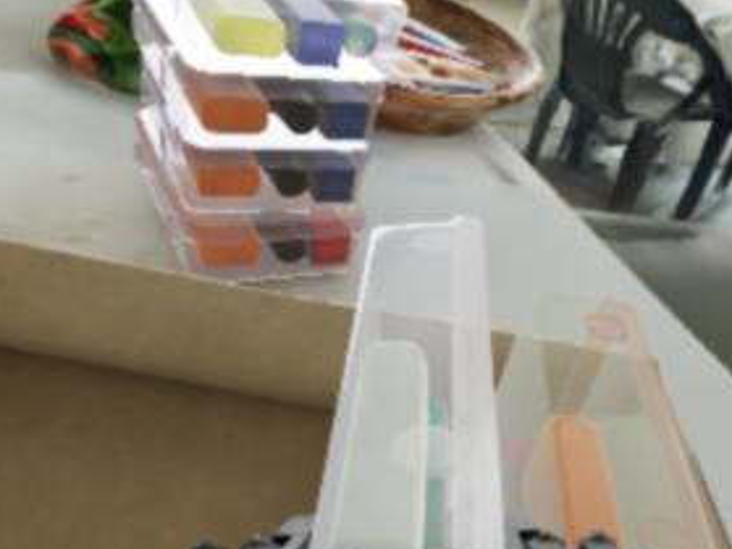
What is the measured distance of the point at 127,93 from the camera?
2.068ft

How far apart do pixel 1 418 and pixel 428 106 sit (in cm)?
41.0

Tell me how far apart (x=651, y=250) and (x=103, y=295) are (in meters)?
0.555

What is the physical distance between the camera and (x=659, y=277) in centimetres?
67.5

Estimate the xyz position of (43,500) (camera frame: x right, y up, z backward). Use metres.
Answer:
(-0.120, -0.086, -0.293)

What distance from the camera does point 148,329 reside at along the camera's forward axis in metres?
0.345

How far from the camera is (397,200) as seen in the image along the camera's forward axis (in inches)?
22.22

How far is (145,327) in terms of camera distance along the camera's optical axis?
34.5cm

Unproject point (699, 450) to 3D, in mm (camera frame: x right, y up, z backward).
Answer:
(181, -95, -380)

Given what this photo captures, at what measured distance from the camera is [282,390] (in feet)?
1.165

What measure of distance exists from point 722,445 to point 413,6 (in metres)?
0.678

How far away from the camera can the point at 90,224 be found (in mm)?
464

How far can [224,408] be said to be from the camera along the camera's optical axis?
348 mm

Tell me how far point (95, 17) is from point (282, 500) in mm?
497
